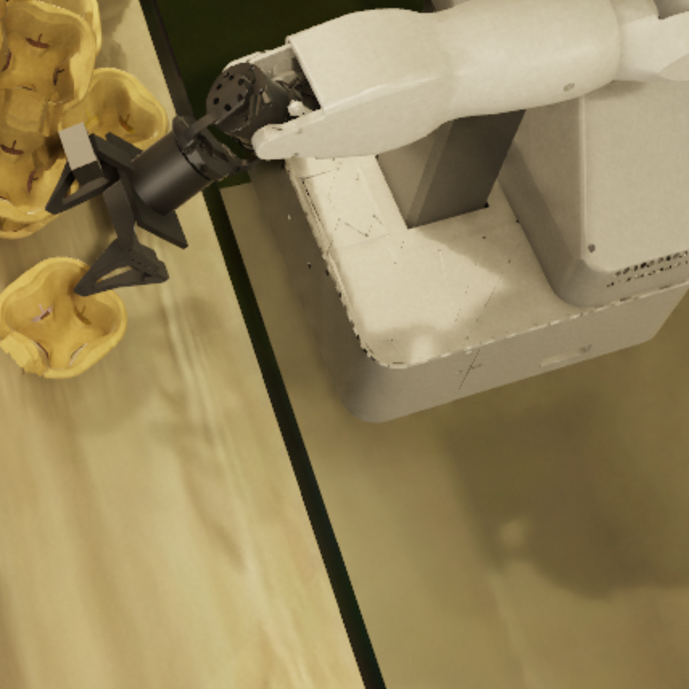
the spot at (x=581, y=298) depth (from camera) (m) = 2.18
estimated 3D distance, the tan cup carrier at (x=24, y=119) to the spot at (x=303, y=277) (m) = 0.85
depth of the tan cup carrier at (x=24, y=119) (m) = 1.50
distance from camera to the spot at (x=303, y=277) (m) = 2.31
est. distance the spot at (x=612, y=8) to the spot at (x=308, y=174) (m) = 0.87
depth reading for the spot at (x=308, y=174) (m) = 2.24
